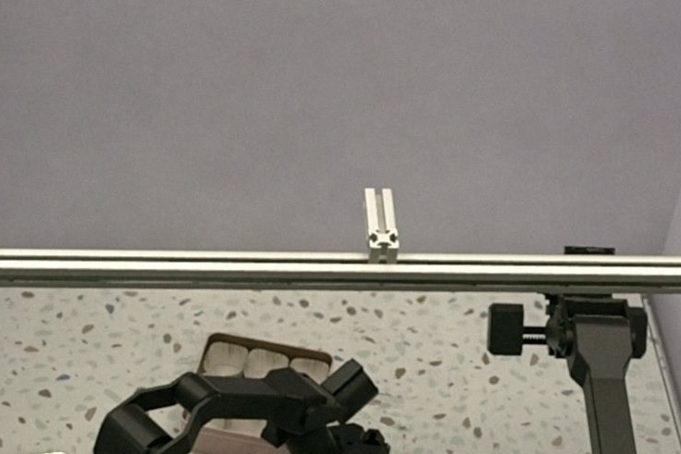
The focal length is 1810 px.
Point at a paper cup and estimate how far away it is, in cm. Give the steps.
Pixel: (218, 358)
Edges: (206, 354), (244, 365)
Apparent size = √((244 − 206)² + (365 − 354)²) = 40 px
True size ≈ 5.8 cm
Depth = focal length × true size / apparent size = 1810 × 5.8 / 40 = 262.4 cm
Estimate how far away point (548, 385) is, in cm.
254.1
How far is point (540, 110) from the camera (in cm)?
248.9
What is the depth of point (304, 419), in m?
2.106
